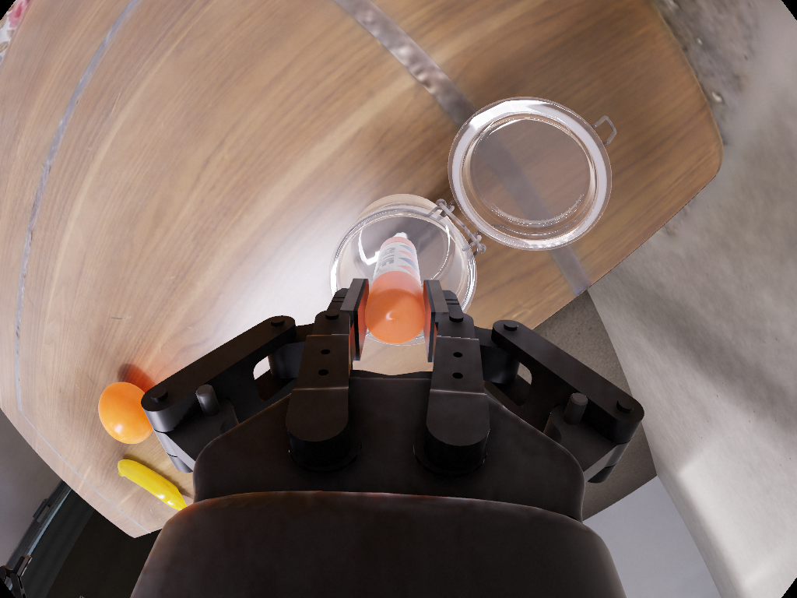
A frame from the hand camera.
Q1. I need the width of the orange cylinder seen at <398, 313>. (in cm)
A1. I'd put it at 2.5 centimetres.

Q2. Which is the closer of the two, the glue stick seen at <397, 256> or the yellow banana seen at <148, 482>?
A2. Looks like the glue stick.

